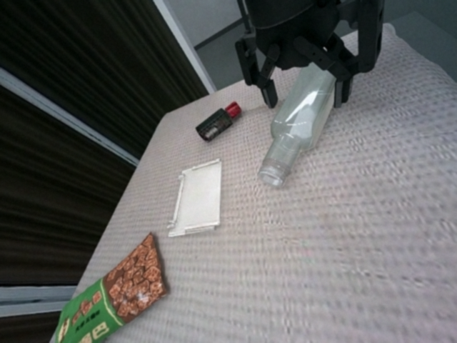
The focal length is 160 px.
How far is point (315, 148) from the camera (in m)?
0.236
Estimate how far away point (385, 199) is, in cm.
16.8
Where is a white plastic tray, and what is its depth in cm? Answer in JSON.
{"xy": [206, 179], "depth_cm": 30.3}
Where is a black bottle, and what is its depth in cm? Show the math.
Location: (223, 120)
Edge pixels: (200, 136), (229, 114)
Size in pixels = sqrt((229 - 200)^2 + (136 - 114)^2) = 36 px
True size ≈ 7.8 cm
Depth = focal length * true size / size in pixels = 160 * 7.8 / 36 = 34.7 cm
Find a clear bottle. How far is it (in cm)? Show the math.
Location: (313, 83)
Edge pixels: (278, 109), (321, 130)
Size in pixels = sqrt((321 - 278)^2 + (130 - 109)^2) = 48 px
True size ≈ 6.9 cm
Depth = focal length * true size / size in pixels = 160 * 6.9 / 48 = 23.0 cm
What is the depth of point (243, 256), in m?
0.202
